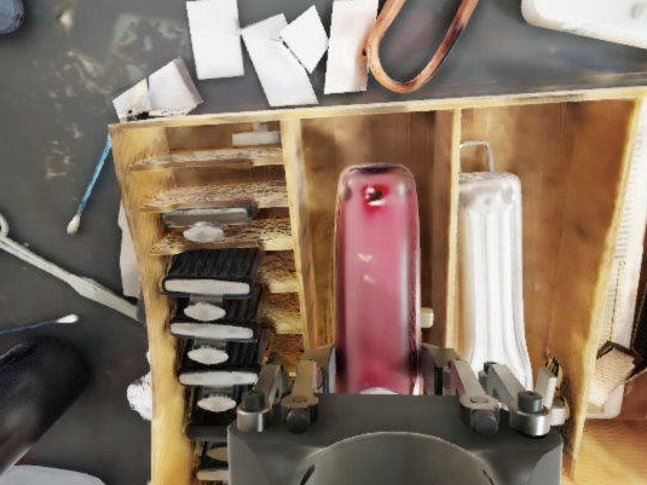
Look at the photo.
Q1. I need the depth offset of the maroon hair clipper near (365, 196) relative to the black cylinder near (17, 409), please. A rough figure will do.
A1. -3 inches

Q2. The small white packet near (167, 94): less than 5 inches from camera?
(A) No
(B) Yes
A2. A

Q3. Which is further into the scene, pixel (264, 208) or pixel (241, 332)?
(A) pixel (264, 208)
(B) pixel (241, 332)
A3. A

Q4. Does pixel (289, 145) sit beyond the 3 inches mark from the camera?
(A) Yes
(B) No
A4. A

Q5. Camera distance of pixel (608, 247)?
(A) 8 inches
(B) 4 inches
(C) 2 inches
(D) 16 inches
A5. A

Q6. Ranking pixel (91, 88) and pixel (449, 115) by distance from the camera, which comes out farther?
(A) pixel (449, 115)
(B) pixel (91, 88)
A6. B

